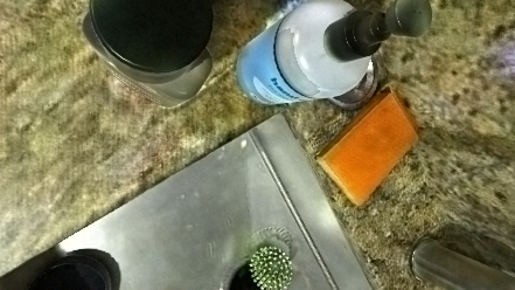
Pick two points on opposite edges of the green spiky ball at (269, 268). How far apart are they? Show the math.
True span ≈ 6.1 cm
Edge pixels: (254, 263), (291, 277)
Span in the image = √((291 − 254)² + (277 − 263)²) = 40 px
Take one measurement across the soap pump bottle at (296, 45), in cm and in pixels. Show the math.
True span ≈ 6.0 cm
Edge pixels: (286, 14), (314, 99)
Span in the image = √((314 − 286)² + (99 − 14)²) = 89 px
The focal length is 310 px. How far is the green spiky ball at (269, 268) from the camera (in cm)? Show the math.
Depth = focal length × true span ÷ span in the image = 310 × 6.1 ÷ 40 = 47.3 cm
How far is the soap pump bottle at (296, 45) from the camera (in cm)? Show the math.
Depth = focal length × true span ÷ span in the image = 310 × 6.0 ÷ 89 = 20.9 cm
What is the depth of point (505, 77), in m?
0.247
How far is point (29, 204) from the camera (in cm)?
25.1
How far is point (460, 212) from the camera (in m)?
0.365
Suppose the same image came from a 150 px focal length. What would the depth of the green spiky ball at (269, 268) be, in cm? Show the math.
Depth = focal length × true span ÷ span in the image = 150 × 6.1 ÷ 40 = 22.9 cm
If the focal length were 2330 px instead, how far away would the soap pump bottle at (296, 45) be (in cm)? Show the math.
Depth = focal length × true span ÷ span in the image = 2330 × 6.0 ÷ 89 = 157.1 cm
